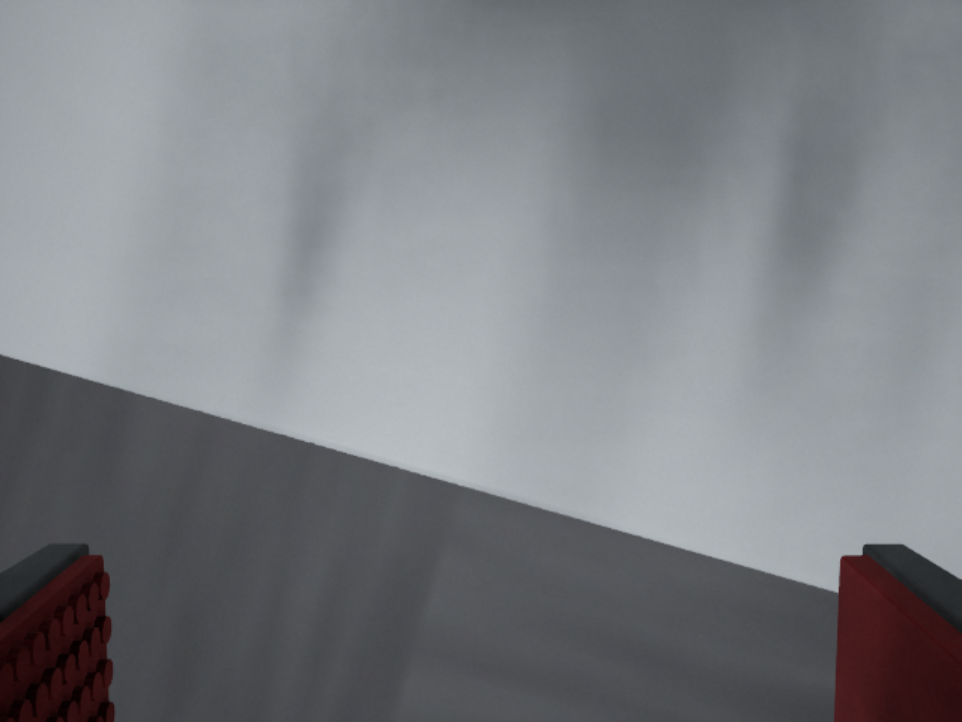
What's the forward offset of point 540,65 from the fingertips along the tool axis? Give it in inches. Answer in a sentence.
The gripper's remaining advance to be level with point 540,65 is 3 inches.

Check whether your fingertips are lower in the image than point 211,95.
Yes.

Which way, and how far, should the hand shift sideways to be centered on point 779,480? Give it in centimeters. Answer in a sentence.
The off-center distance of point 779,480 from the gripper centerline is 6 centimeters right.

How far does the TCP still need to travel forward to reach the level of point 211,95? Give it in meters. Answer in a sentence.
The gripper's remaining advance to be level with point 211,95 is 0.08 meters.

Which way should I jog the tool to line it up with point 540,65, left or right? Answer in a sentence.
To bring the tool in line with point 540,65, nudge it right.

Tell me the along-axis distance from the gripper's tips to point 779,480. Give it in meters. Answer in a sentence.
In the pointing direction, the distance still to close between the jaws and point 779,480 is 0.08 meters.

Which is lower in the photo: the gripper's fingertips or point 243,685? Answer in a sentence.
Point 243,685 is lower in the photo.

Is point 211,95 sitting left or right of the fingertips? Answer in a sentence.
Aligning the TCP with point 211,95 requires a shift to the left.

